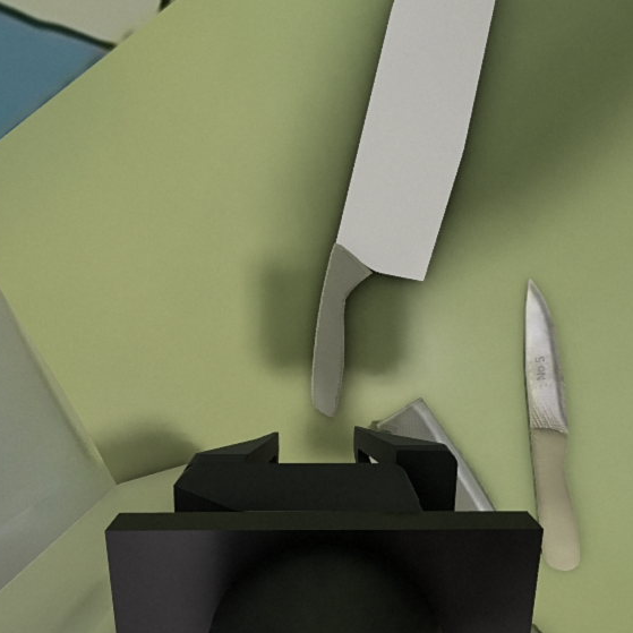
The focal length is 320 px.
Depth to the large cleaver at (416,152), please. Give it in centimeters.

21.2 centimeters

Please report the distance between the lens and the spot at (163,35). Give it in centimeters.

23.5 centimeters

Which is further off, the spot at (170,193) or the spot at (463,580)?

The spot at (170,193)

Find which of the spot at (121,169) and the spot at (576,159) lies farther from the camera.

The spot at (121,169)

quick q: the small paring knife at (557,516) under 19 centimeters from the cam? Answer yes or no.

No

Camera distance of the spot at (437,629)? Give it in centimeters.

6.8 centimeters

